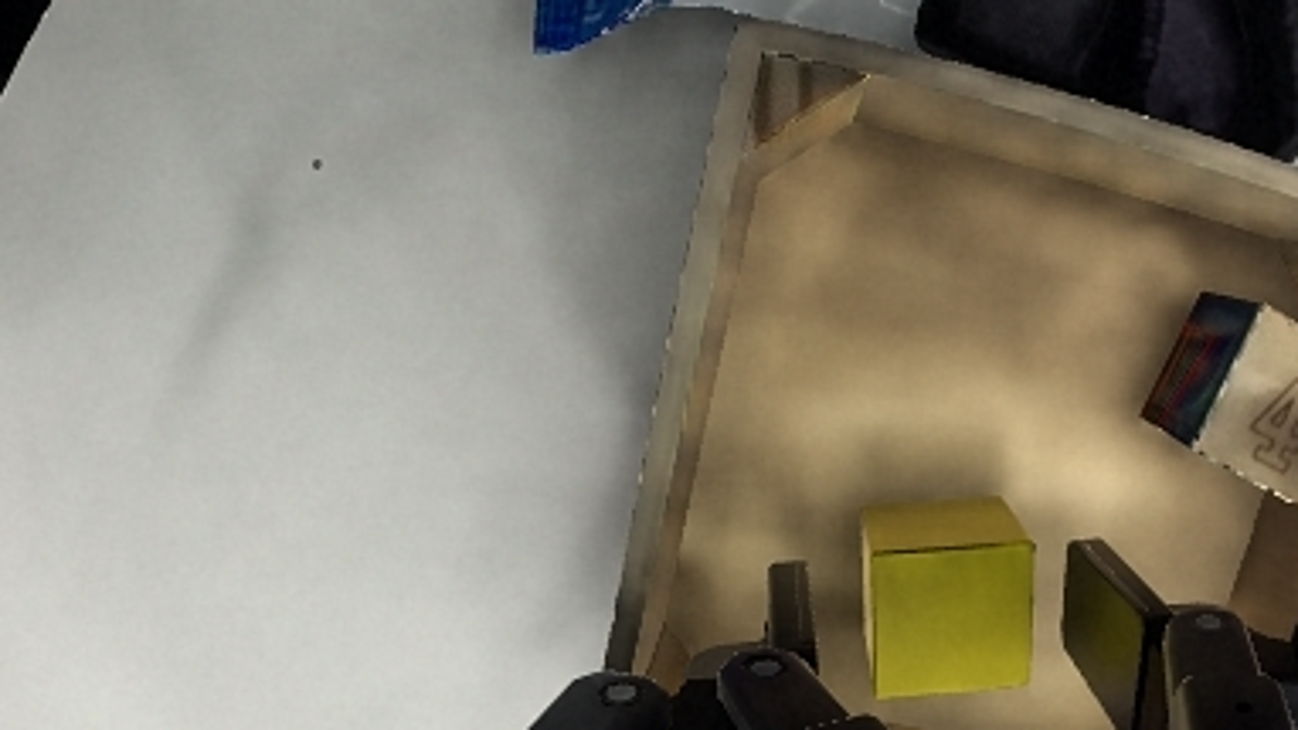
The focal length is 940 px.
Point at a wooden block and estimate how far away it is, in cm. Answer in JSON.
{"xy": [1275, 402], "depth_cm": 15.1}
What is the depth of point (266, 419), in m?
0.196
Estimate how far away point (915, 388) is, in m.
0.184
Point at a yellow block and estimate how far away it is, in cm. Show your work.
Pixel: (963, 558)
Endpoints: (863, 602), (1032, 591)
Size in the image = sqrt((1032 - 863)^2 + (602 - 591)^2) = 169 px
Actual size: about 3.0 cm
Distance from the camera = focal length * actual size / size in the image = 940 * 3.0 / 169 = 16.7 cm
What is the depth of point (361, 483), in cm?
19.6
